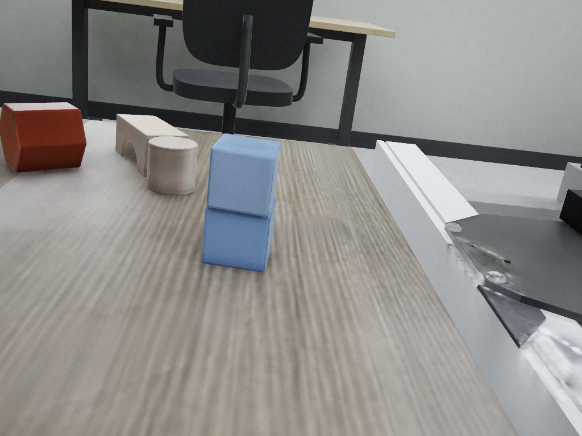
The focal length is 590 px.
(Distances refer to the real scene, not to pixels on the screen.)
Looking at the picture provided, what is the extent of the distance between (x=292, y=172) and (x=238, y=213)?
17.1cm

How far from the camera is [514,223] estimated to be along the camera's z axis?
1.273 feet

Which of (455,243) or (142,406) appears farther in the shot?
(455,243)

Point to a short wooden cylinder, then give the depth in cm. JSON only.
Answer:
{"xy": [165, 165], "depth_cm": 34.4}

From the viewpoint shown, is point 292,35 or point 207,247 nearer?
point 207,247

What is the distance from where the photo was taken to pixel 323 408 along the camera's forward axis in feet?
0.612

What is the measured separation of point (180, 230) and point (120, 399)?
135 mm

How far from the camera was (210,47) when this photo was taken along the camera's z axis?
2142mm

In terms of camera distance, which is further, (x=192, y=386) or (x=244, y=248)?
(x=244, y=248)

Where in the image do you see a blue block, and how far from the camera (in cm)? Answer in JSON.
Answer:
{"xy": [254, 179], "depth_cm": 25.3}

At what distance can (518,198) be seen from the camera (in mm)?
605

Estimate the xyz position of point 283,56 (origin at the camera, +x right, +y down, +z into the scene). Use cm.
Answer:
(-2.7, -60.6, 221.2)

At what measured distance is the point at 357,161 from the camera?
0.482 m

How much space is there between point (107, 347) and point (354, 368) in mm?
86

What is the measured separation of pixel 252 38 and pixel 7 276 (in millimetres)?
2034

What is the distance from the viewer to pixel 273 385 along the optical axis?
0.638 ft

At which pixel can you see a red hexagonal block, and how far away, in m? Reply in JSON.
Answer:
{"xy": [53, 128], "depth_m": 0.352}

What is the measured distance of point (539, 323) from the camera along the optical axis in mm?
274

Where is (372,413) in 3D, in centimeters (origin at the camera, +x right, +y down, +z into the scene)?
(2.6, 6.2, 18.7)

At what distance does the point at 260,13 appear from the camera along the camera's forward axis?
6.942 feet
